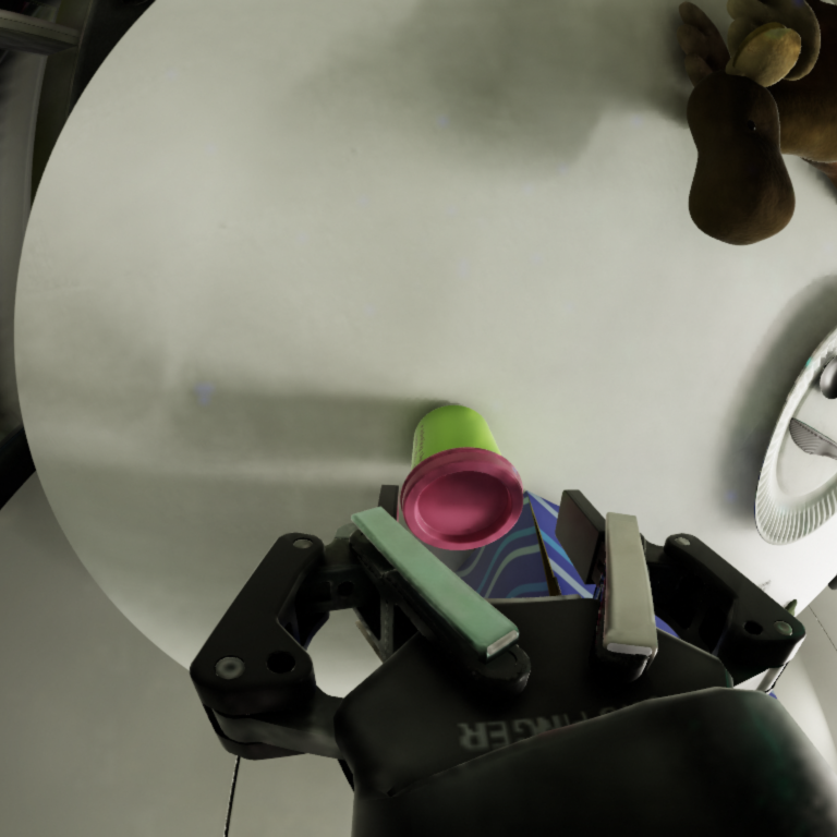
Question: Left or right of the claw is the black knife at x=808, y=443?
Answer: To reach the black knife at x=808, y=443, the hand has to go right.

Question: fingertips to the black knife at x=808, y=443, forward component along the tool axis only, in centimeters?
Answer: The fingertips would draw even with the black knife at x=808, y=443 after a forward move of 5.2 cm.

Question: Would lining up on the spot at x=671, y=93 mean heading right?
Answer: Yes

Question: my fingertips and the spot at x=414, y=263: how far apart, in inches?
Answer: The spot at x=414, y=263 sits 4.1 in from the gripper's fingertips.

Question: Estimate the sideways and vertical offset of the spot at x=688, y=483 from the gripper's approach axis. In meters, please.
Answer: The in-plane displacement from the gripper axis to the spot at x=688, y=483 amounts to 0.157 m to the right and 0.027 m down.

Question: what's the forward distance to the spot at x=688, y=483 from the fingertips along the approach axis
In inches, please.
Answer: In the pointing direction, the distance still to close between the jaws and the spot at x=688, y=483 is 2.5 in.

